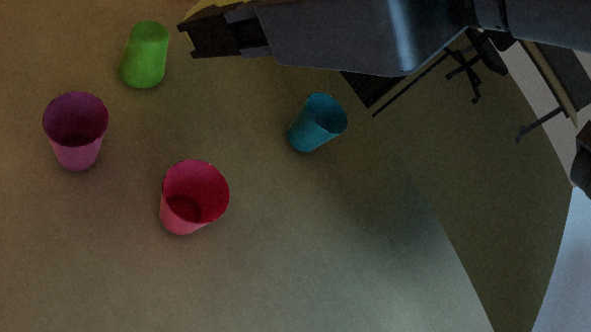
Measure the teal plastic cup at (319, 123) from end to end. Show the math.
True span ≈ 10.1 cm
Edge pixels: (302, 151), (335, 99)
Span in pixels = √((335 − 302)² + (151 − 99)²) = 62 px
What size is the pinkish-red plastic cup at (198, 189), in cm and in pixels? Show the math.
True span ≈ 8.3 cm
Edge pixels: (160, 209), (223, 177)
Span in pixels = √((223 − 160)² + (209 − 177)²) = 71 px
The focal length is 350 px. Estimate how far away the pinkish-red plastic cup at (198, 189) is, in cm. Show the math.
Depth = focal length × true span ÷ span in pixels = 350 × 8.3 ÷ 71 = 40.9 cm
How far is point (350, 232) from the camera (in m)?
0.553
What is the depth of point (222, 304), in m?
0.427
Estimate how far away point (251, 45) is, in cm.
26.1
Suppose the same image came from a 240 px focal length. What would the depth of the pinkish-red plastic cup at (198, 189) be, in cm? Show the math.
Depth = focal length × true span ÷ span in pixels = 240 × 8.3 ÷ 71 = 28.1 cm
